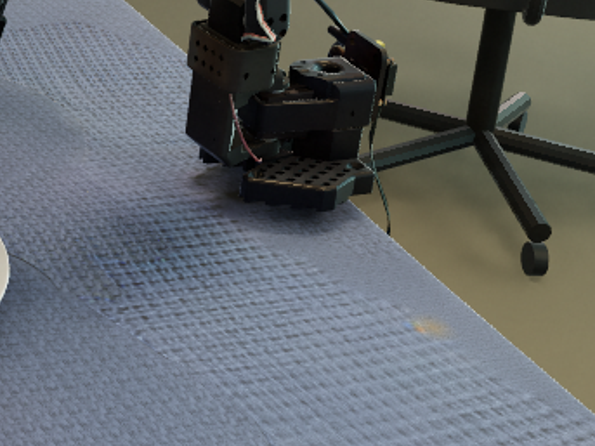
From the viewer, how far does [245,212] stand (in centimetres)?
93.2

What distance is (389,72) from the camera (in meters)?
0.94

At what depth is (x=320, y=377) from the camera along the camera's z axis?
0.77m

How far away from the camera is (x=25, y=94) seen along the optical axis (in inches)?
41.75

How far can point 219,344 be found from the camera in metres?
0.79

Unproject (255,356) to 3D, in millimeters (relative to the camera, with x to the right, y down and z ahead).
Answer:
(-23, 70, 783)

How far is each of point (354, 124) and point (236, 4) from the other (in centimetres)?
12.7

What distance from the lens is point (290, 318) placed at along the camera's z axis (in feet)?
2.70

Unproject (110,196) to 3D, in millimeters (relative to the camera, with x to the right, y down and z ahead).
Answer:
(-119, -16, 927)

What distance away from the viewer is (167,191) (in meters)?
0.94

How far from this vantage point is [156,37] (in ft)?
3.94

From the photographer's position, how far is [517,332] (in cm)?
232.6

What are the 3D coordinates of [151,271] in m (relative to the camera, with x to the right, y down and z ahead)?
(-0.084, 0.028, 0.849)
